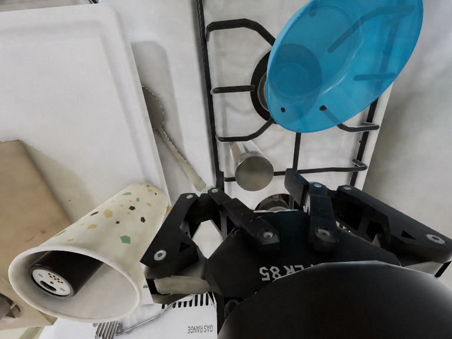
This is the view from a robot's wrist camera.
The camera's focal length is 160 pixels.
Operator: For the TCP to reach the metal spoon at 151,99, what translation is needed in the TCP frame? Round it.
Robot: Left by 12 centimetres, then up by 8 centimetres, then forward by 7 centimetres
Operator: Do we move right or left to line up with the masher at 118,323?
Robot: Left
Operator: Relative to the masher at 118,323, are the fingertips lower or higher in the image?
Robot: Higher
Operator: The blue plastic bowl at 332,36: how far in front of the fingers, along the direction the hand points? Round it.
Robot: 4 centimetres
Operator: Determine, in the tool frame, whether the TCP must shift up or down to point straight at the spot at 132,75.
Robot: Up
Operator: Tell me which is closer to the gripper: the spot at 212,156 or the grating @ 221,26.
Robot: The spot at 212,156
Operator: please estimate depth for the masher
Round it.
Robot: 29 centimetres
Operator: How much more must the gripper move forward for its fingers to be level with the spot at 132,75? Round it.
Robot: 3 centimetres
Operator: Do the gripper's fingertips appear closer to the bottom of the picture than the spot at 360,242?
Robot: No
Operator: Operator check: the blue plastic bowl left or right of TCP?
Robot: Right
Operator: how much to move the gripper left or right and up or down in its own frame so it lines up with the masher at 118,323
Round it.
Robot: Left by 23 centimetres, then down by 31 centimetres
